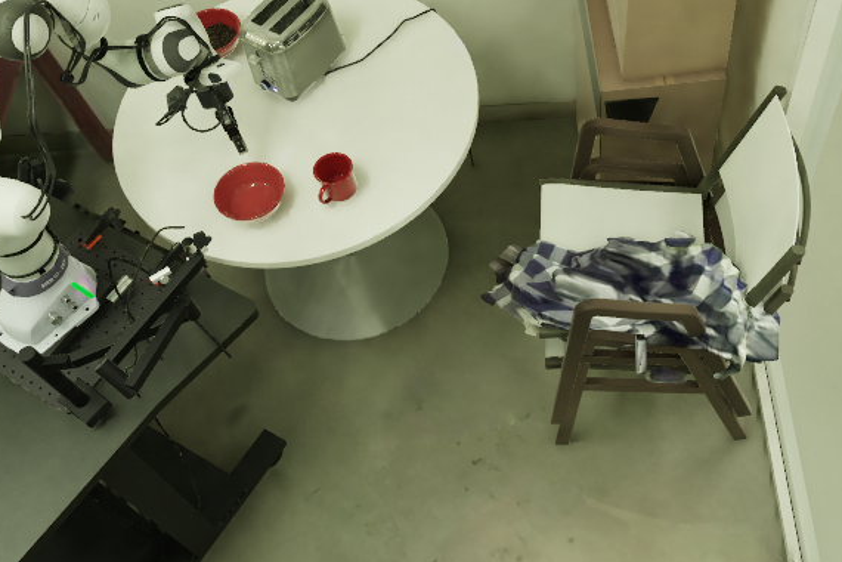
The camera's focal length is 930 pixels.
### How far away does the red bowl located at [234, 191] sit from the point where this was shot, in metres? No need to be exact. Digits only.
2.2

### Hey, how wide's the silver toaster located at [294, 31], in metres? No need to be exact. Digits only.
0.3

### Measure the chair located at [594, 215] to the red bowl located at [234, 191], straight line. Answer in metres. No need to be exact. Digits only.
0.9

